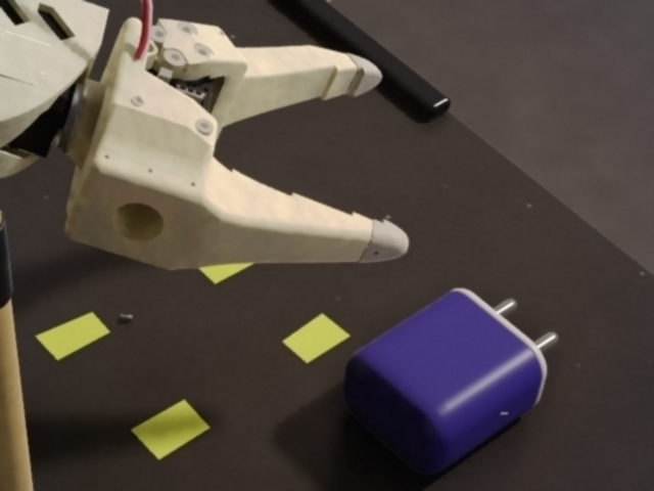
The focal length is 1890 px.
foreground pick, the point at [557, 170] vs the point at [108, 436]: The point at [108, 436].
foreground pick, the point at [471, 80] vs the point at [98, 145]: The point at [98, 145].
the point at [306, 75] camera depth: 60.1 centimeters.
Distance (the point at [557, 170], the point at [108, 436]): 124.1 centimeters.
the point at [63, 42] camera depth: 55.5 centimeters.
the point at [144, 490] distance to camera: 57.0 centimeters.
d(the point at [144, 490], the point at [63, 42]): 13.6 centimeters.
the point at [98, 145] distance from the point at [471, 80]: 135.9 centimeters.
